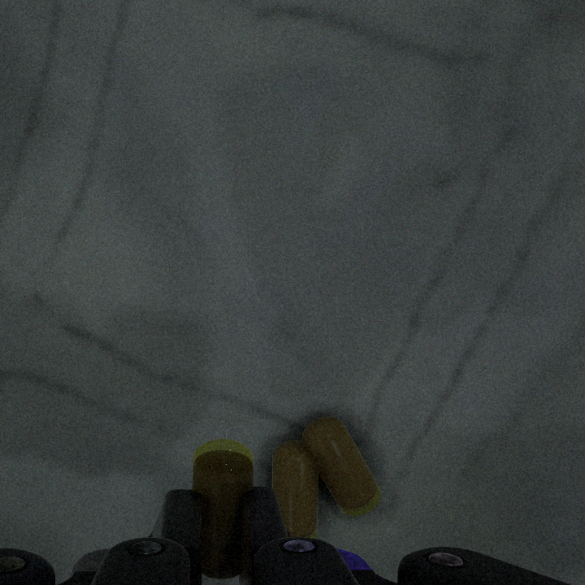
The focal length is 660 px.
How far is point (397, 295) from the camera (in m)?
0.173
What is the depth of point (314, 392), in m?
0.177
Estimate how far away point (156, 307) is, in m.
0.178
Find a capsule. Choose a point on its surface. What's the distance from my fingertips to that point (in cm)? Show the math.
Where the fingertips would meet: at (222, 537), depth ~ 13.3 cm
Capsule: at (351, 500), depth ~ 17.1 cm
Forward = object depth - fingertip depth = 17.1 - 13.3 = 3.8 cm
Right of the fingertips ~ 3.4 cm
Down from the fingertips ~ 0.5 cm
Distance = sqrt(forward**2 + right**2 + down**2) = sqrt(3.8**2 + 3.4**2 + 0.5**2) = 5.1 cm
